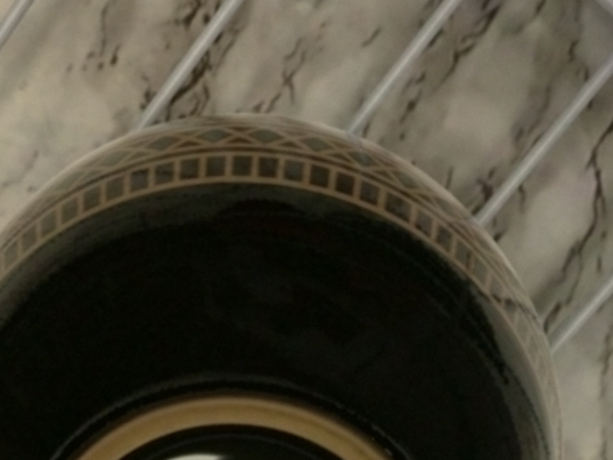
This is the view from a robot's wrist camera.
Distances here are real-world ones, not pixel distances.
The distance from the point at (124,456) to the point at (417,451) is 4 centimeters.
The distance from the point at (485,378) to the point at (302,454) is 3 centimeters.
The distance from the point at (212,287) to the point at (476,393) is 4 centimeters.
Of the point at (188,154) and the point at (302,454), the one farther from the camera is the point at (188,154).
The depth of the point at (212,287) is 12 centimeters.
Along the camera's viewing axis, the point at (485,378) is 12 centimeters out.
The camera is separated from the point at (417,451) by 12 centimeters.
